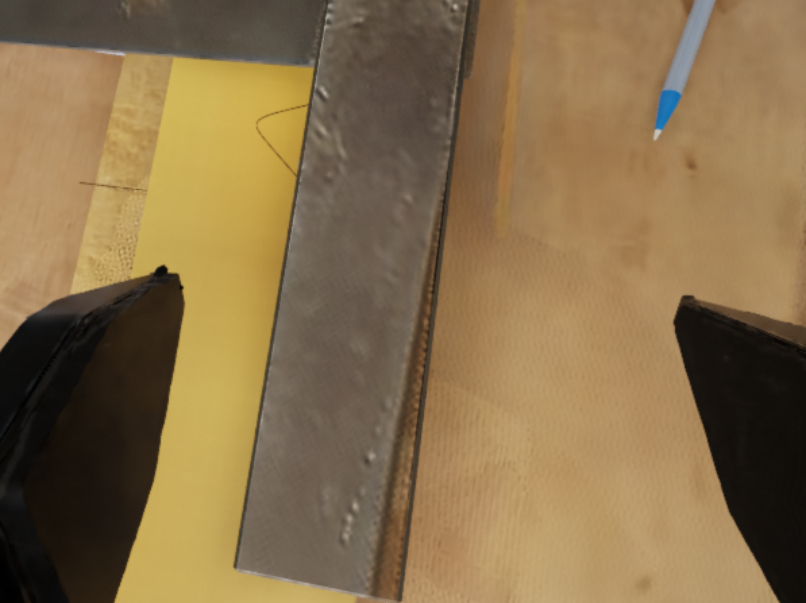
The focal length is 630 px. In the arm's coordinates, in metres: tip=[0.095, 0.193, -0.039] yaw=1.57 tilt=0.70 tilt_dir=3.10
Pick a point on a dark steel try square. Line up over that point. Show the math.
Dark steel try square: at (366, 51)
Where the gripper would land: (397, 314)
Offset right in the picture ≈ -0.010 m
Offset up in the picture ≈ 0.065 m
Picture right, in the arm's axes = (cos(yaw), sin(yaw)) = (cos(1.57), sin(1.57)) = (0.001, 1.000)
Picture up, in the arm's axes = (-sin(yaw), cos(yaw)) = (-1.000, 0.001)
Move = offset right · picture right + offset up · picture up = -0.010 · (0.001, 1.000) + 0.065 · (-1.000, 0.001) = (-0.065, -0.010) m
New position = tip + move = (0.095, 0.193) + (-0.065, -0.010) = (0.030, 0.183) m
Length of the move = √((-0.065)² + (-0.010)²) = 0.066 m
Lined up before the move (within 0.02 m)? 0.066 ≥ 0.02, so no
